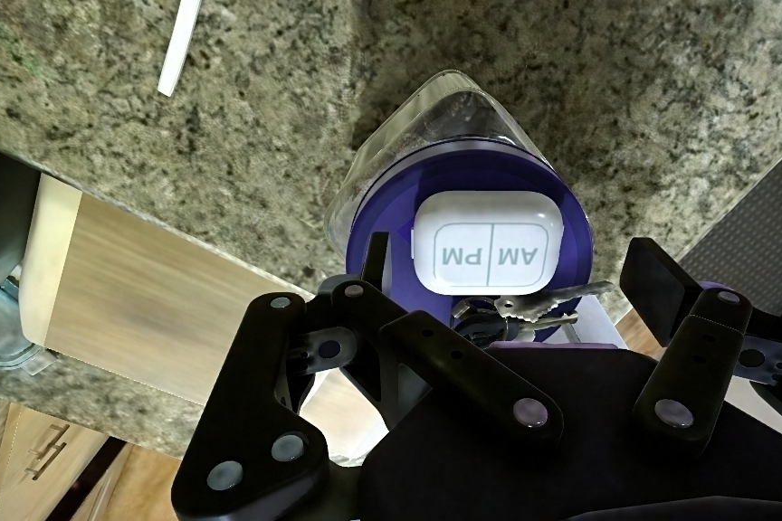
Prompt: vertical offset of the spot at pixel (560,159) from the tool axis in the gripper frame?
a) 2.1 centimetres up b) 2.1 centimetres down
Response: b

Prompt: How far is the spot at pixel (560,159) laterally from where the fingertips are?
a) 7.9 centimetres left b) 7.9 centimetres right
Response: b

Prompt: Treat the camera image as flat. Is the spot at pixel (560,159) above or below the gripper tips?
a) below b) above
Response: b

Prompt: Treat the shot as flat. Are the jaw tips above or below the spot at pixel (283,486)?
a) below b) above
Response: b

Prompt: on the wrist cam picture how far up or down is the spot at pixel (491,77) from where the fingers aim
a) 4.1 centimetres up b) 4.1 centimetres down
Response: a

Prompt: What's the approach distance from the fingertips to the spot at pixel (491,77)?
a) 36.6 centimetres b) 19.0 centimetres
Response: b

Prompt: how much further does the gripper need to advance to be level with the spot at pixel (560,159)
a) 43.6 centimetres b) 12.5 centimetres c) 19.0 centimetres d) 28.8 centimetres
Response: c

